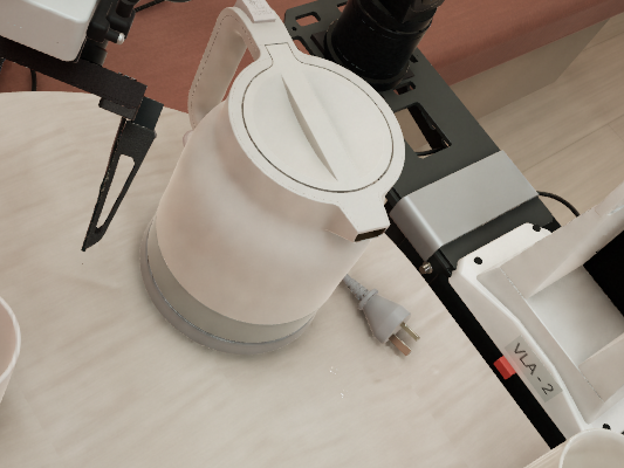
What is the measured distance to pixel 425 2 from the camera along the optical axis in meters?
0.830

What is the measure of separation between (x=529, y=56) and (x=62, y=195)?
1454 mm

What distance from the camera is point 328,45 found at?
0.914 m

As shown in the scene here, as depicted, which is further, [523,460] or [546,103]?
[546,103]

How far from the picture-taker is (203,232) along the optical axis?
1.927ft

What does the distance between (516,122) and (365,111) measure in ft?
5.348

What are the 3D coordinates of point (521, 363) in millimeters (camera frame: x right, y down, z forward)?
(182, 113, 811)

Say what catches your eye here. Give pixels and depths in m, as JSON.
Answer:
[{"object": "white kettle", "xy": [230, 239], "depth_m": 0.576}]

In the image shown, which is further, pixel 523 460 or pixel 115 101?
pixel 523 460

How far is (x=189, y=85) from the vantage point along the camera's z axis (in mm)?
1231

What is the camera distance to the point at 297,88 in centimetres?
58.6

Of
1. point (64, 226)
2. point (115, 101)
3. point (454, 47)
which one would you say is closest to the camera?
point (115, 101)

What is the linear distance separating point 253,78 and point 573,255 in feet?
1.036

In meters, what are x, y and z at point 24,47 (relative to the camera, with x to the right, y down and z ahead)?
(-0.139, -0.090, 0.445)

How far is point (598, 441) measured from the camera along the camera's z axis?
655mm

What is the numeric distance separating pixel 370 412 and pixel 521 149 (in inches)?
59.76

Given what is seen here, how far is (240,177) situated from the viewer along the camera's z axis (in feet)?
1.822

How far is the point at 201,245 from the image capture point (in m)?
0.595
